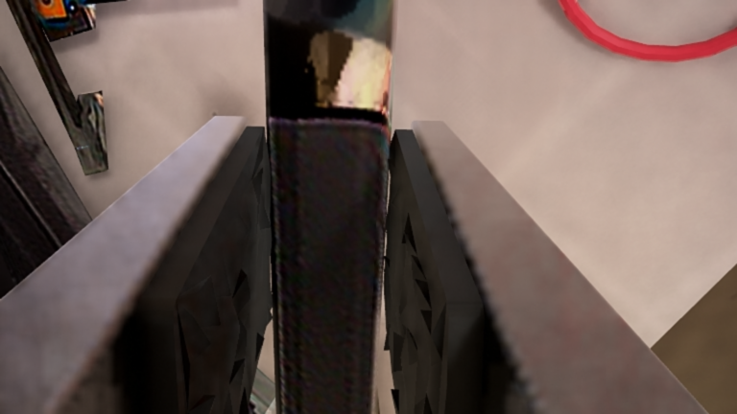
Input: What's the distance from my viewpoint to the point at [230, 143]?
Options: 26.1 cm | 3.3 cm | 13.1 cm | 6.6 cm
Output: 6.6 cm
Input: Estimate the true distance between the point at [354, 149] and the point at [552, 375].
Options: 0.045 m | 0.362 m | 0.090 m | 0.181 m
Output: 0.045 m
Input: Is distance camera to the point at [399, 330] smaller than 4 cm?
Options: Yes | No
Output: No
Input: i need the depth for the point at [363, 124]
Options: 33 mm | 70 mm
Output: 70 mm
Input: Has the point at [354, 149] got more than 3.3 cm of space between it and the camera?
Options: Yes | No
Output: Yes
